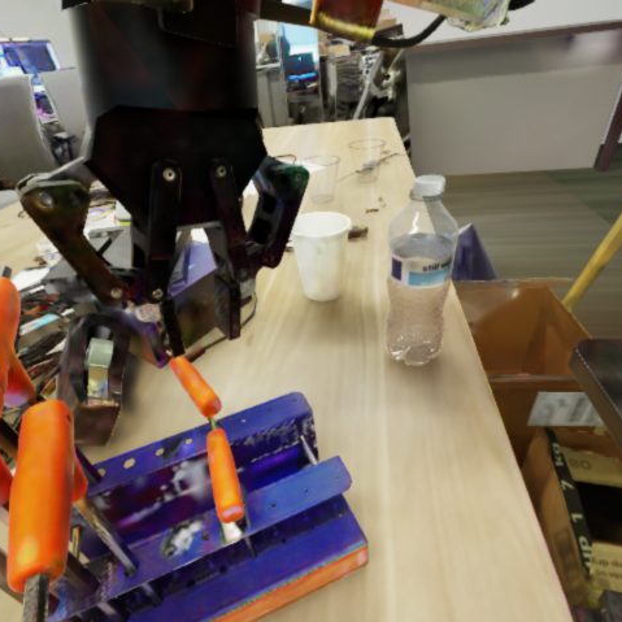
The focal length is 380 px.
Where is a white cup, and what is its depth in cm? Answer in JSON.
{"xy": [327, 239], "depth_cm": 48.9}
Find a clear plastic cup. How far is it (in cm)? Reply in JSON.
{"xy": [370, 161], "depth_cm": 94.6}
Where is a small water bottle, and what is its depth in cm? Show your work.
Pixel: (418, 326)
Opposite edges: (388, 275), (450, 278)
Size in pixels = √((450 - 388)² + (278 - 275)²) = 62 px
True size ≈ 5.8 cm
Distance = focal length · true size / size in pixels = 380 · 5.8 / 62 = 35.5 cm
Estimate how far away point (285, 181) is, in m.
0.204
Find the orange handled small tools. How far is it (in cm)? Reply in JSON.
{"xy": [200, 391], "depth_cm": 23.9}
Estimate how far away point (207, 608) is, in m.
0.230
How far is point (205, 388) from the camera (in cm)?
24.0
